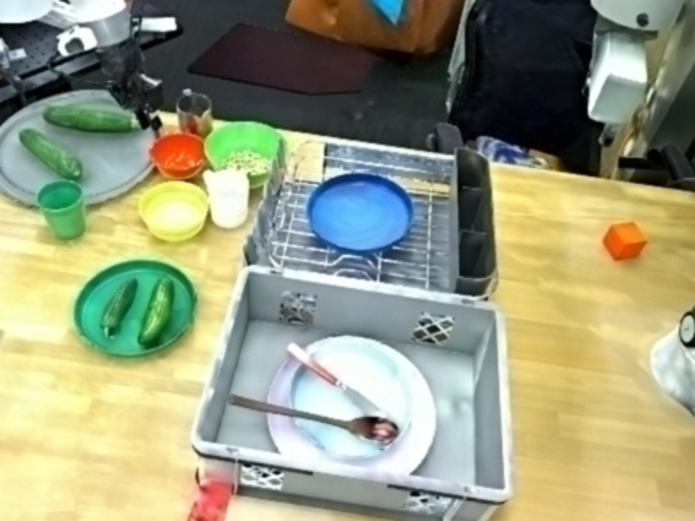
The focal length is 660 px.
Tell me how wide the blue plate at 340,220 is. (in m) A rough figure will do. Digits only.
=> 0.2
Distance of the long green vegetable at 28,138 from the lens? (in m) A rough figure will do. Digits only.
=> 1.3
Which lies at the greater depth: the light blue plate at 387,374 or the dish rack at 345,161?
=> dish rack
